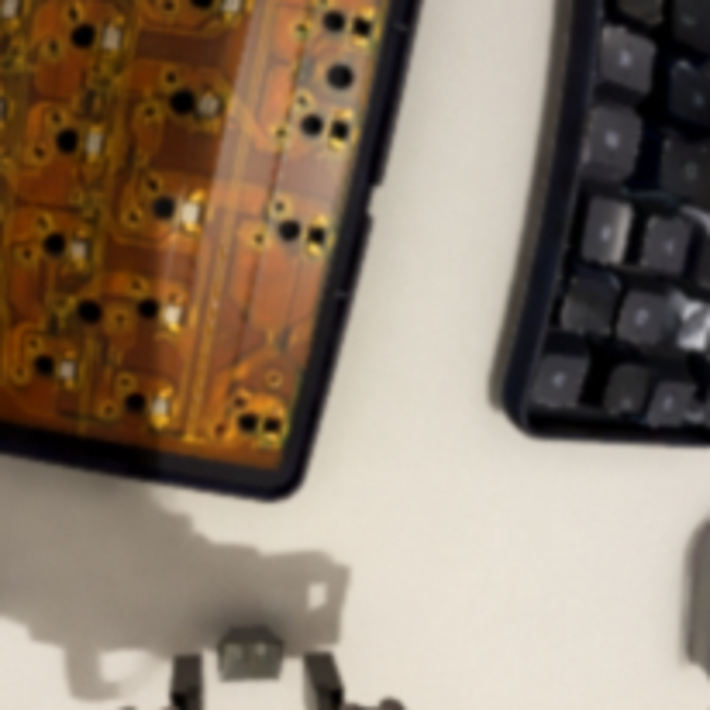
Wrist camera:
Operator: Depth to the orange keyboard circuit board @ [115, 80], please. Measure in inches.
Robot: 3.7 inches
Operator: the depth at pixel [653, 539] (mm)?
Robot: 191 millimetres
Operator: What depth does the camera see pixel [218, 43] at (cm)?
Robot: 9.5 centimetres
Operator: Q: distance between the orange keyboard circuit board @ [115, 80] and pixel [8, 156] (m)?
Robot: 0.024 metres
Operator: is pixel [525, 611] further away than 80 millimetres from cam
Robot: Yes
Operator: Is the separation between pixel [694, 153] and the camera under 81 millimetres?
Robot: No
